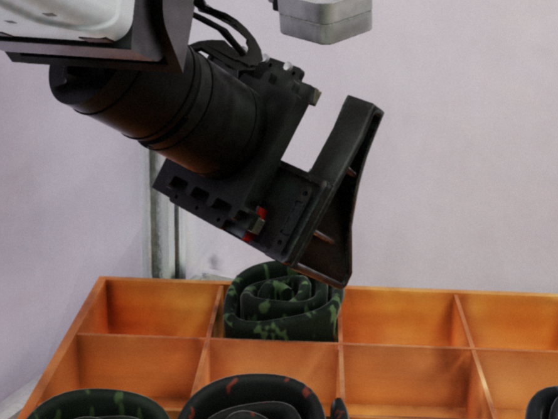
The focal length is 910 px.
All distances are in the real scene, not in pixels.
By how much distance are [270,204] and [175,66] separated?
0.123m

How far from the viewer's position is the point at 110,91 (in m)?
0.426

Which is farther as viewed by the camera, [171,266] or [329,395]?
[171,266]

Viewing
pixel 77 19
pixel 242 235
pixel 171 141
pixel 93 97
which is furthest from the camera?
pixel 242 235

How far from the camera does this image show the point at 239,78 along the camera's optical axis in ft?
1.724

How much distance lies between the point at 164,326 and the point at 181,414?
0.638 ft

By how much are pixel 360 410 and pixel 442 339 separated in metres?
0.111

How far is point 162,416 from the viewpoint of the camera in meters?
0.473

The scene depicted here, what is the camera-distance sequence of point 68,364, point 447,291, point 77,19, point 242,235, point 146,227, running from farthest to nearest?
point 146,227
point 447,291
point 68,364
point 242,235
point 77,19

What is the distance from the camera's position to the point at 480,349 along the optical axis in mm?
569

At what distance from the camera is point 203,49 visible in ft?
1.575

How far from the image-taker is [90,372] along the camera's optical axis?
587mm

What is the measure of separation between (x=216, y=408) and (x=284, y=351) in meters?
0.093

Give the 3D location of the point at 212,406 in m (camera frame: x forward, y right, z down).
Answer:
(0.490, -0.036, 0.107)

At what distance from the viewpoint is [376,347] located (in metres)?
0.571

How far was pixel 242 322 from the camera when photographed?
1.926 ft

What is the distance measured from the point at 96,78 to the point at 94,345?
0.704 ft

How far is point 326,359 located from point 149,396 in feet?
0.389

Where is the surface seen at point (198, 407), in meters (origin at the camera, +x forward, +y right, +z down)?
(0.482, -0.043, 0.105)

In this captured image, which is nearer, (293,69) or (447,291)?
(293,69)

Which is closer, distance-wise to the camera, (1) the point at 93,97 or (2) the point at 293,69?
(1) the point at 93,97

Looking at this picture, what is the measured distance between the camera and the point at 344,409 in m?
0.475

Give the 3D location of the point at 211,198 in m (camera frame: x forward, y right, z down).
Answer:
(0.508, -0.038, -0.006)
